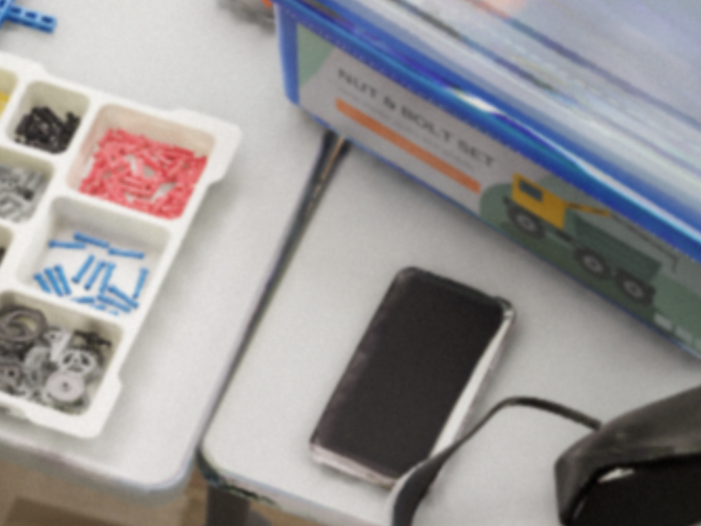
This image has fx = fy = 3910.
depth of pixel (670, 226) Approximately 8.0 feet.
How far from the camera would you say the smartphone at (371, 440) is? Approximately 8.2 feet.
Find out if pixel (177, 179) is farther than 10 feet from the camera
Write 1 for yes and 0 for no. 0
Tell me how far into the scene pixel (43, 125) sits, measured from the camera. Approximately 8.7 feet.
From this vantage point, how far off is pixel (15, 314)? Approximately 8.3 feet.
